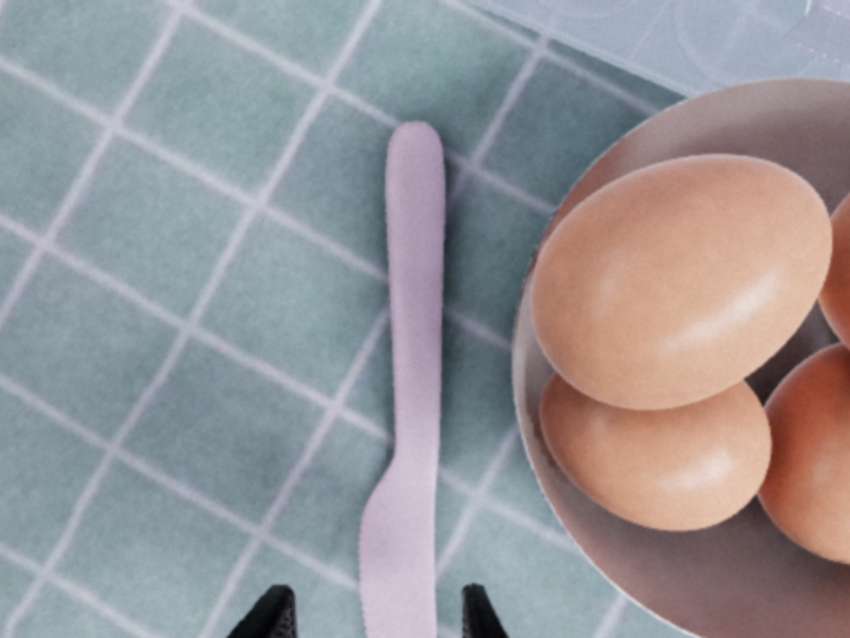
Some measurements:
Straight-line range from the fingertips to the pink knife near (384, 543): 1.1 inches.
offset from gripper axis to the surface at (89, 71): Left 3.4 inches; up 5.0 inches.
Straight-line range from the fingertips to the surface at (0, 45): 7.5 inches.
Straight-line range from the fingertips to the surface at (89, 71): 6.7 inches.
